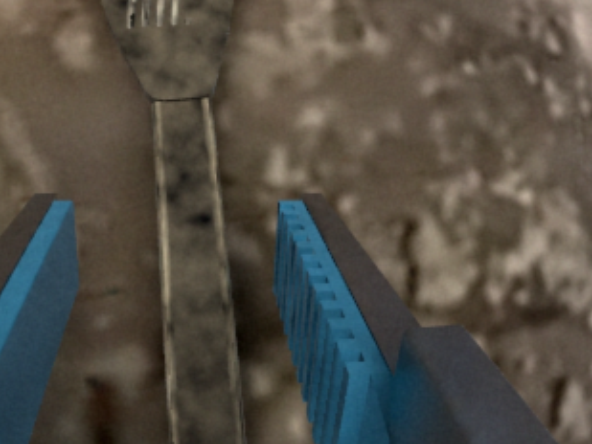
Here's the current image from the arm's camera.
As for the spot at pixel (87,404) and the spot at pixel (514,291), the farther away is the spot at pixel (514,291).
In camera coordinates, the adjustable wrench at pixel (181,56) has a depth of 13.5 centimetres.
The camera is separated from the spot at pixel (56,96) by 13.8 centimetres.
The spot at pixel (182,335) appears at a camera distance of 13.2 centimetres.
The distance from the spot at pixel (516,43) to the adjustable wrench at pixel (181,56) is 9.4 centimetres.
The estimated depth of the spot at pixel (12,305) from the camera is 6.0 centimetres.
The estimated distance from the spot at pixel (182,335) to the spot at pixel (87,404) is 2.9 centimetres.
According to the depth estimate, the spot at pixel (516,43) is 16.1 centimetres from the camera.
